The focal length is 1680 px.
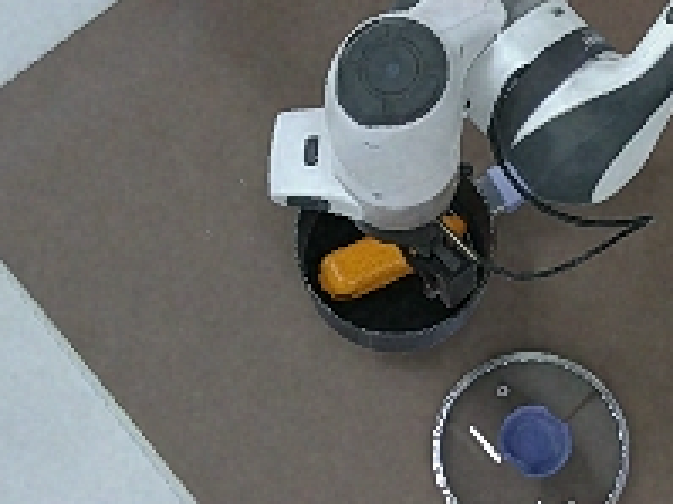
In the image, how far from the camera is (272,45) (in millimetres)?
1566

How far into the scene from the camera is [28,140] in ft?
5.082

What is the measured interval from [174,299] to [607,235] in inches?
15.43

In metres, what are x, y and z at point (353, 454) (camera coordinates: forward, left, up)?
(1.459, -0.015, -0.177)

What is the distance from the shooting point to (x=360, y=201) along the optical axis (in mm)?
1136

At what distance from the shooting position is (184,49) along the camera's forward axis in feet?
5.131

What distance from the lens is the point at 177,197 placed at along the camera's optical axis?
153.0 centimetres

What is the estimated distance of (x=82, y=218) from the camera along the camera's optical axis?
152.7 centimetres

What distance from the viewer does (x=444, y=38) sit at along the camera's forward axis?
102.4 cm

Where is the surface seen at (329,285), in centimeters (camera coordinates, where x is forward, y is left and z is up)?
(146.9, 0.5, -3.0)

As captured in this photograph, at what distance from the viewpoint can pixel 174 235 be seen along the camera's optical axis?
4.986ft

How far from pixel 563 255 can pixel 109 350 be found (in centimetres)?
41.1
